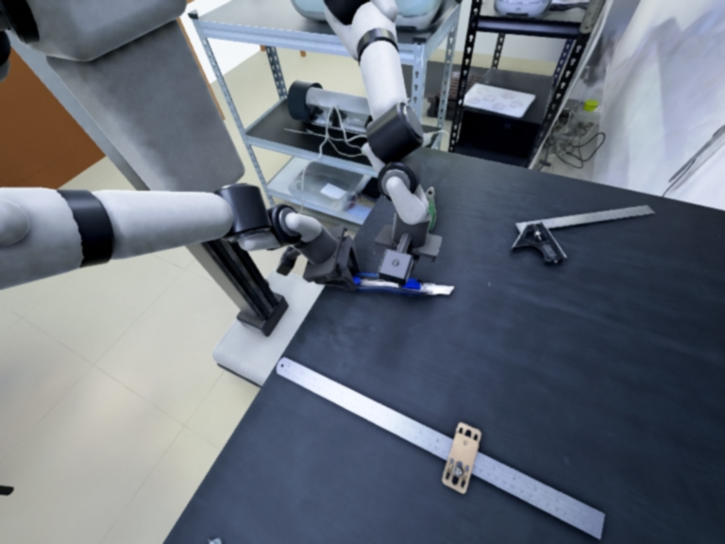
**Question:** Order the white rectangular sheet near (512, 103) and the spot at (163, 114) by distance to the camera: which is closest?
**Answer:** spot at (163, 114)

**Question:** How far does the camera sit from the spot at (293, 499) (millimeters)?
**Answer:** 406

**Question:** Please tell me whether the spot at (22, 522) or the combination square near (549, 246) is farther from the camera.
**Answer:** spot at (22, 522)

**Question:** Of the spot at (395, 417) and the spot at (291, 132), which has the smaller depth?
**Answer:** spot at (395, 417)

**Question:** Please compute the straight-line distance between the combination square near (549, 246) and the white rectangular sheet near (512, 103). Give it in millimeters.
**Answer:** 1145

